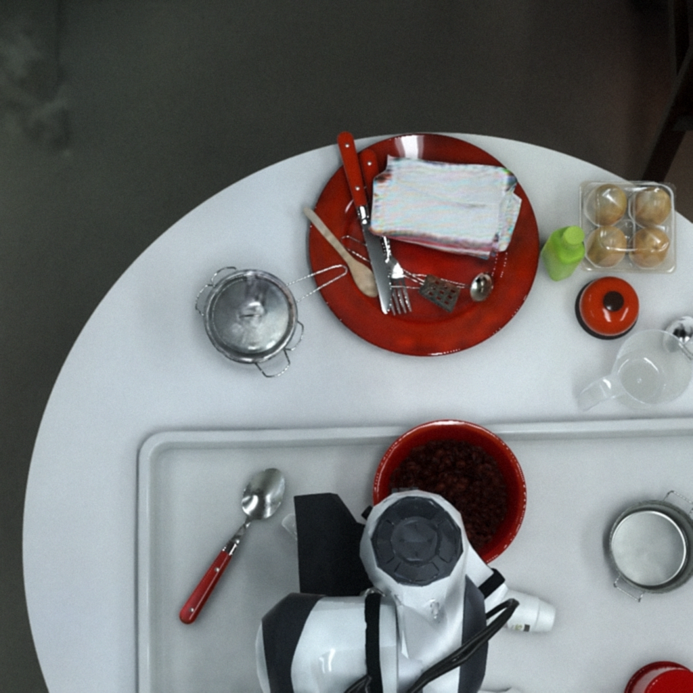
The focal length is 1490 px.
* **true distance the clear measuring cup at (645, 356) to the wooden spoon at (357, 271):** 0.34m
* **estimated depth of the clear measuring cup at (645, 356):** 1.66m
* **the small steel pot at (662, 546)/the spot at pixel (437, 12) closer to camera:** the small steel pot at (662, 546)
